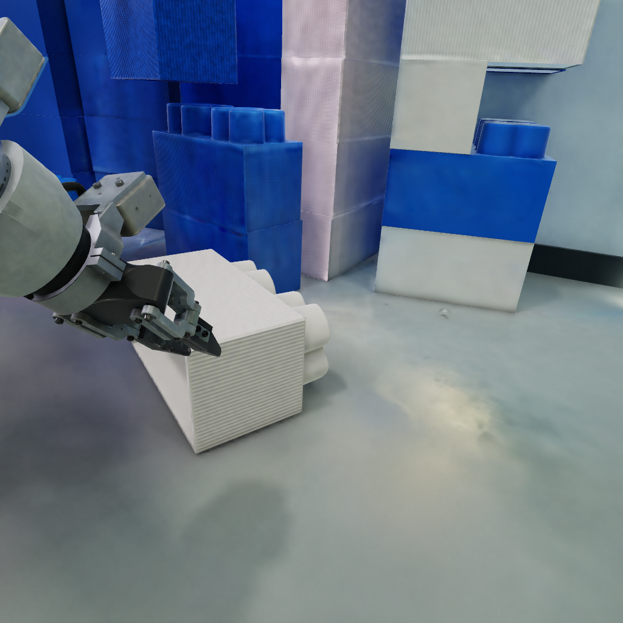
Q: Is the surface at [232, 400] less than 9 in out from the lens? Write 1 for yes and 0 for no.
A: 0
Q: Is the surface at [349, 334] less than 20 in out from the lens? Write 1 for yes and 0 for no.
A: 0
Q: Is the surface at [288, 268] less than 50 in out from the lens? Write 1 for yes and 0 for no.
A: 1
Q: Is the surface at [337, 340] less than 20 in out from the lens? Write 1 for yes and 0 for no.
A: 0
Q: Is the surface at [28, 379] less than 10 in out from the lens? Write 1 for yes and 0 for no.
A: 0
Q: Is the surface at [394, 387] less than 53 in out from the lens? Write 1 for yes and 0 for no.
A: 1
